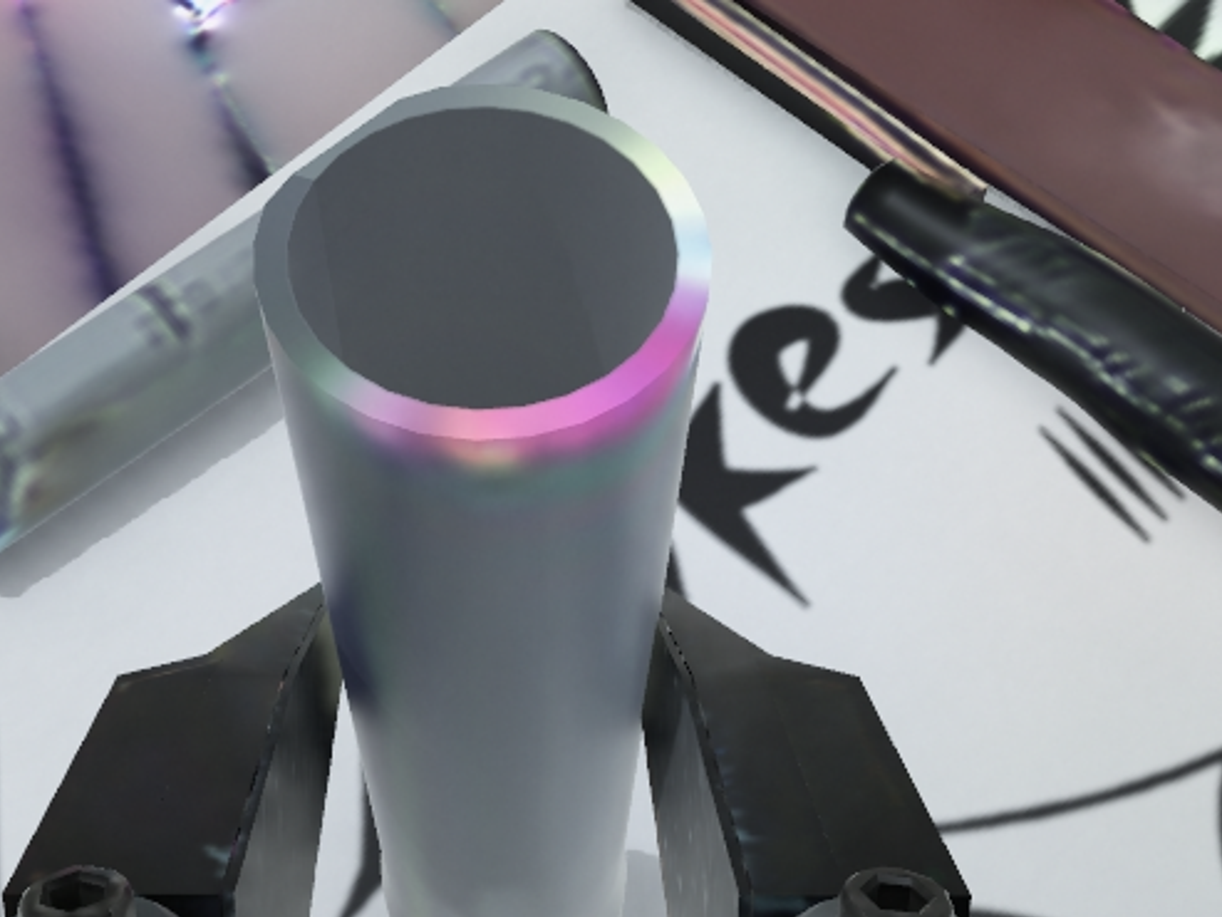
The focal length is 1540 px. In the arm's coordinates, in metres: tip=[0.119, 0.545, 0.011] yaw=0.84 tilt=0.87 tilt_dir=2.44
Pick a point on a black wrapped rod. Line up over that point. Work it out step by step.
Black wrapped rod: pixel (1163, 407)
Spot straight below the gripper: (511, 863)
Gap right in the picture ≈ 0.096 m
Gap up in the picture ≈ 0.065 m
Picture right, in the arm's axes = (cos(yaw), sin(yaw)) = (cos(0.84), sin(0.84)) = (0.667, 0.745)
Picture up, in the arm's axes = (-sin(yaw), cos(yaw)) = (-0.745, 0.667)
Move = gap right × picture right + gap up × picture up = 0.096 × (0.667, 0.745) + 0.065 × (-0.745, 0.667) = (0.016, 0.115) m
Target = tip + move = (0.119, 0.545) + (0.016, 0.115) = (0.135, 0.660) m
Length of the move = √(0.016² + 0.115²) = 0.116 m
Lined up already (within 0.02 m)? 0.116 ≥ 0.02, so no
